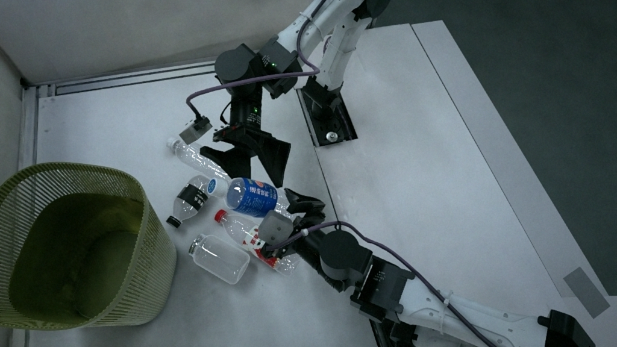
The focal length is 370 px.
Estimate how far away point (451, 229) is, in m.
0.941
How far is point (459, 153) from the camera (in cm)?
104.6
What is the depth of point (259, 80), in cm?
50.0
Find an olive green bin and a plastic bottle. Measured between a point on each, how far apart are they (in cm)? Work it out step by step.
Olive green bin: pixel (125, 258), depth ≈ 83.7 cm
Plastic bottle: pixel (198, 193), depth ≈ 86.3 cm
Difference across the image ≈ 21.6 cm
Depth difference = 86.3 - 83.7 = 2.6 cm
Total distance = sqrt(difference across the image^2 + depth difference^2) = sqrt(21.6^2 + 2.6^2) = 21.8 cm
